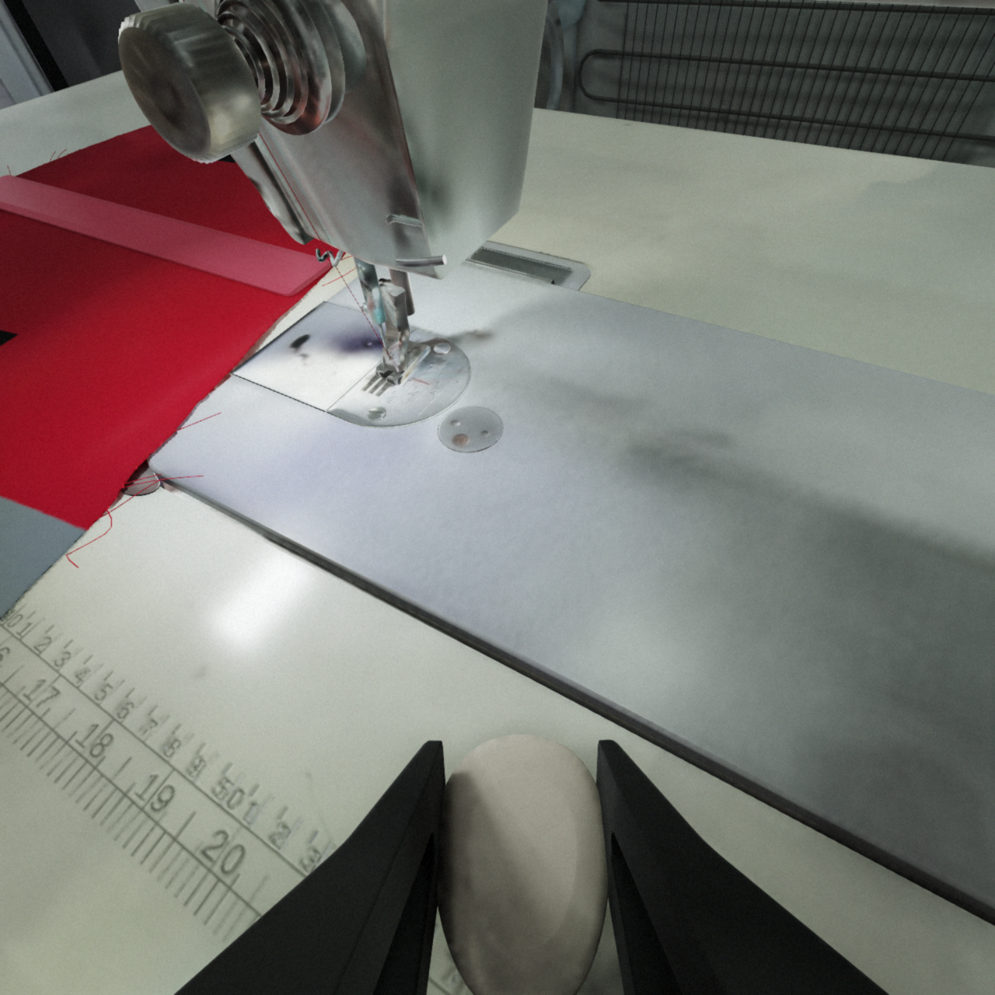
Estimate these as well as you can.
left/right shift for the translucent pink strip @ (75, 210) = 283 millimeters left.
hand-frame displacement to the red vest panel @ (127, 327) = 191 millimeters left; 78 millimeters up; 191 millimeters forward.
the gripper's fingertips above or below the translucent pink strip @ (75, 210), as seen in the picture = Below.
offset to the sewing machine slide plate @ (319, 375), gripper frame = 85 millimeters left; 59 millimeters up; 152 millimeters forward.
